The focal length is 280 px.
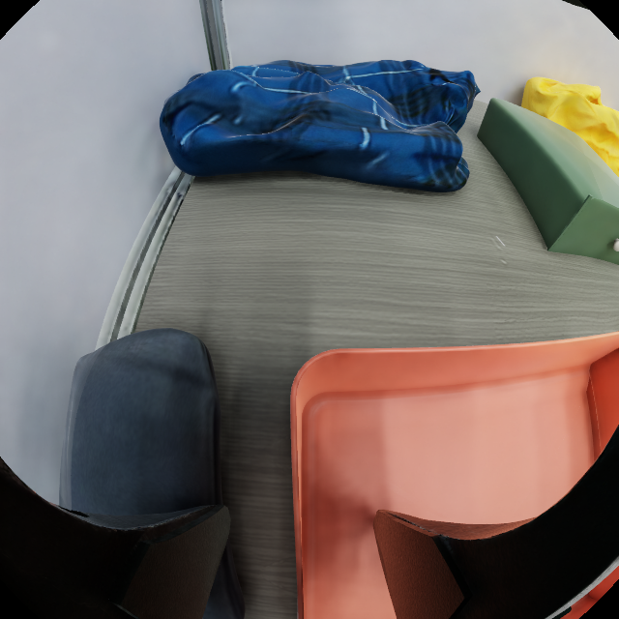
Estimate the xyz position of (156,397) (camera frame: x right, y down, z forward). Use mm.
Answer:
(-60, 34, 96)

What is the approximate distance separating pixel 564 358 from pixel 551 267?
12.1 centimetres

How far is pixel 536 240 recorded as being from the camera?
7.29 inches

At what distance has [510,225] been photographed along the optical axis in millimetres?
191

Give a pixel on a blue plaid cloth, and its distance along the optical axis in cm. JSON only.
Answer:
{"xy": [309, 106], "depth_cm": 17.7}

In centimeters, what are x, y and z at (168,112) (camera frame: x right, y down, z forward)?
(-11.0, -15.3, 16.4)

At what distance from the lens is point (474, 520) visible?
0.096 metres

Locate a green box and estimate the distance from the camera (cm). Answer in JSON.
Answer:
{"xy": [582, 220], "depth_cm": 14.2}

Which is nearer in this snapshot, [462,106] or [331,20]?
[462,106]

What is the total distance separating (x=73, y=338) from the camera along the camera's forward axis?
0.531ft

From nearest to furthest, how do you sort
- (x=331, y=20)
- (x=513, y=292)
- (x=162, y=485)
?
(x=162, y=485), (x=513, y=292), (x=331, y=20)

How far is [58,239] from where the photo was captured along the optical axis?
140 mm

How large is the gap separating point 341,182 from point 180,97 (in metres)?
0.150

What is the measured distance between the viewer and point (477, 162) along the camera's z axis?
23.5cm

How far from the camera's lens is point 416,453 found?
0.116m

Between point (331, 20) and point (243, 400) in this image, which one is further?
point (331, 20)

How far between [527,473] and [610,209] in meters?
0.213

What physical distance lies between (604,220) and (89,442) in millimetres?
368

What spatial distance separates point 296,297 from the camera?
0.158 metres
